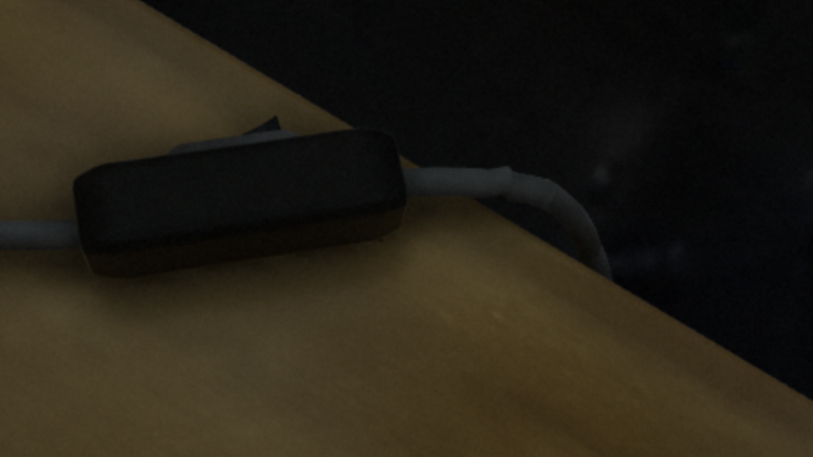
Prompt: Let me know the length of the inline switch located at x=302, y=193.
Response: approx. 6.3 cm

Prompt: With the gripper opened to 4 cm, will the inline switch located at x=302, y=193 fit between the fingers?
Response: yes

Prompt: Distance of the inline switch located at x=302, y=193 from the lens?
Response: approx. 22.9 cm

